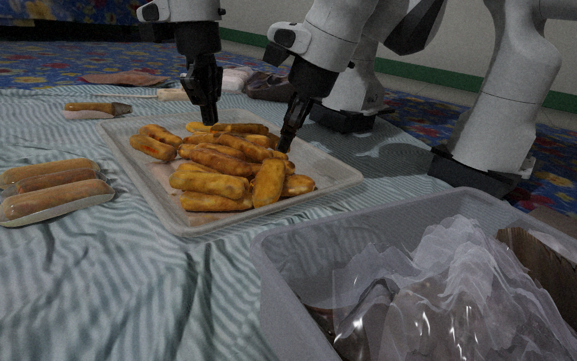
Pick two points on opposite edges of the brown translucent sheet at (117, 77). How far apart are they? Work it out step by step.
Actual size: about 28.5 cm
Opposite edges: (84, 75), (165, 80)
Size in pixels = sqrt((165 - 84)^2 + (80 - 75)^2) = 81 px
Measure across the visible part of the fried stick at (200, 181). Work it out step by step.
Actual size: about 11.9 cm
Opposite edges: (169, 176), (244, 189)
Size in pixels = sqrt((244 - 169)^2 + (189 - 176)^2) = 76 px
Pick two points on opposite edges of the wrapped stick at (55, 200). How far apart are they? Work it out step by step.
Actual size: about 4.2 cm
Opposite edges: (52, 186), (59, 215)
Size in pixels = sqrt((59 - 52)^2 + (215 - 186)^2) = 30 px
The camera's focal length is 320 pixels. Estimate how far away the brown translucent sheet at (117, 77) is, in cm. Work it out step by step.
Distance from the camera = focal length * actual size / size in pixels = 320 * 28.5 / 81 = 112.6 cm
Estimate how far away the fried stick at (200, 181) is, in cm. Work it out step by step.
Distance from the camera = focal length * actual size / size in pixels = 320 * 11.9 / 76 = 50.1 cm
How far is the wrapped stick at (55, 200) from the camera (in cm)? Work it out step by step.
Distance from the camera = focal length * actual size / size in pixels = 320 * 4.2 / 30 = 44.8 cm
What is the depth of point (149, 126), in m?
0.699
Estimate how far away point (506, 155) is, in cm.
62.4
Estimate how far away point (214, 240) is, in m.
0.426
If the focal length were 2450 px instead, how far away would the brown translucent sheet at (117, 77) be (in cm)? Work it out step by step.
Distance from the camera = focal length * actual size / size in pixels = 2450 * 28.5 / 81 = 862.0 cm
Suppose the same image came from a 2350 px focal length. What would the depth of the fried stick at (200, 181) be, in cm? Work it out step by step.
Distance from the camera = focal length * actual size / size in pixels = 2350 * 11.9 / 76 = 368.0 cm
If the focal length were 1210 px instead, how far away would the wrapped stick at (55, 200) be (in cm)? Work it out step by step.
Distance from the camera = focal length * actual size / size in pixels = 1210 * 4.2 / 30 = 169.4 cm
